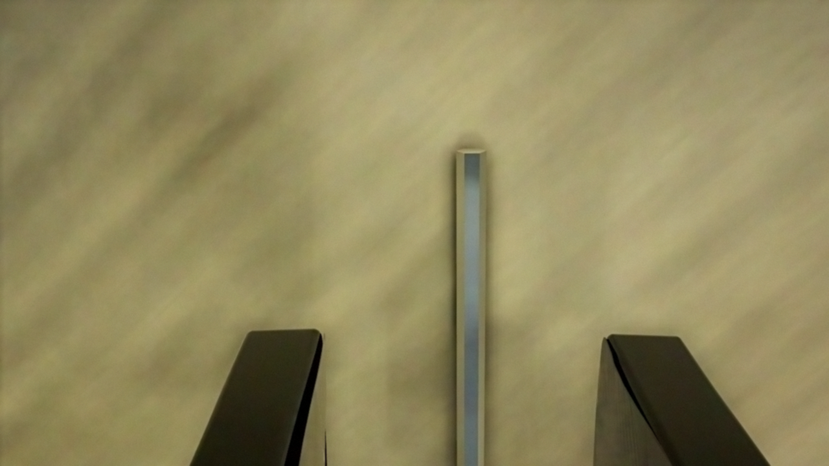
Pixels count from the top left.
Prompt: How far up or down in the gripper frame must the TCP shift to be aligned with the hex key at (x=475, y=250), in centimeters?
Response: 1.2 centimeters up

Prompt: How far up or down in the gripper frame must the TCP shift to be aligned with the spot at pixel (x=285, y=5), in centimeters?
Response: 3.9 centimeters up

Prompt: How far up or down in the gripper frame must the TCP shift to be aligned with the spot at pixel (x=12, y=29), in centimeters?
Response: 3.7 centimeters up

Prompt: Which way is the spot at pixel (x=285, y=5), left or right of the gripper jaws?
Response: Left

